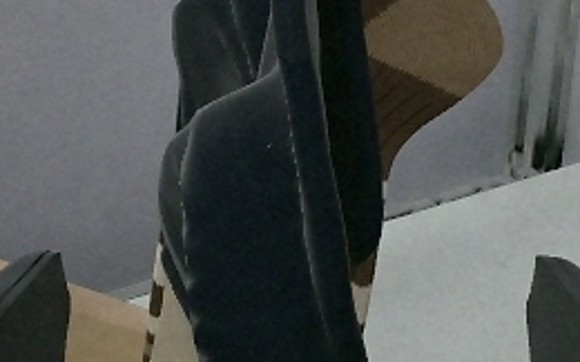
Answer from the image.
camera to the navy sock at (226,191) distance pls
Use mm.
Roughly 159 millimetres from the viewpoint.
point (179,43) or point (128,273) nearer to camera
Point (179,43), it seems.
i need the depth for point (1,77)
Use mm.
It's 632 millimetres away.
between point (63,128) and point (219,7) which is further from camera
I'd go with point (63,128).
